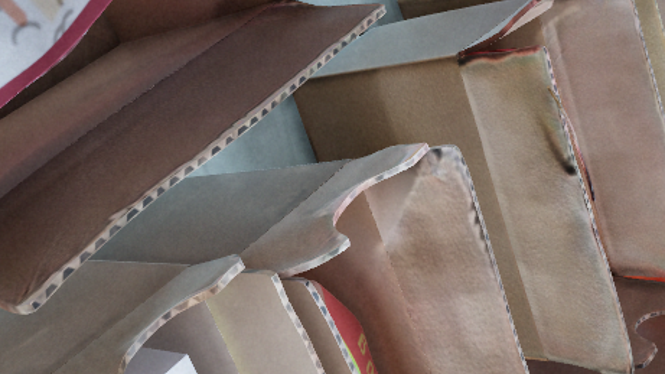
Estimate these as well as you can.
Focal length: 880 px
How much distance separates the camera from the point at (573,277)?
A) 0.287 metres
B) 1.822 metres
C) 0.531 metres
D) 0.984 metres
C
Which object, the point at (182,120) or the point at (659,322), has more distance to the camera?
A) the point at (182,120)
B) the point at (659,322)
B
What's the camera depth reading for the point at (557,62)?
A) 3.237 metres
B) 1.835 metres
C) 0.589 metres
D) 1.040 metres
C
Quick one: depth of the point at (91,124)?
A) 0.345 metres
B) 0.536 metres
C) 1.290 metres
D) 0.831 metres
A
Now find how far the point at (91,124) is from the point at (573,277).
A) 0.153 metres
B) 0.312 metres
C) 0.637 metres
D) 1.301 metres
B
I want to know how far the point at (338,285) is from the camera.
A) 0.336 metres
B) 0.498 metres
B
Give an estimate of the distance between the point at (338,285) and the point at (182,120).
A) 0.194 metres
B) 0.129 metres
A
